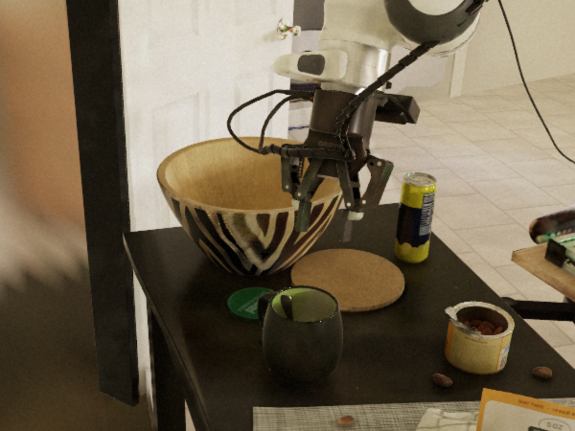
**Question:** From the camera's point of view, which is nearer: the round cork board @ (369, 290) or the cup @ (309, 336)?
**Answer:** It's the cup.

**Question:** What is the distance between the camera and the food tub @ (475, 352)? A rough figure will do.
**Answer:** Roughly 97 cm.

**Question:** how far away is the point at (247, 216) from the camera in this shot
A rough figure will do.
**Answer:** That's 107 cm.

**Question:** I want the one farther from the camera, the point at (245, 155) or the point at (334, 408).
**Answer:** Looks like the point at (245, 155).

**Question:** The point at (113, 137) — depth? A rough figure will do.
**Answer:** It's about 165 cm away.

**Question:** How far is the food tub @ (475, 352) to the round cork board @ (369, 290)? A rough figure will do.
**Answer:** I'd say 23 cm.

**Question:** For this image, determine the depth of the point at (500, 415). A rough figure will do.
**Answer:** I'd estimate 67 cm.

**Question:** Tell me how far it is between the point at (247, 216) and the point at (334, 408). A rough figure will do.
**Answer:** Roughly 30 cm in a straight line.

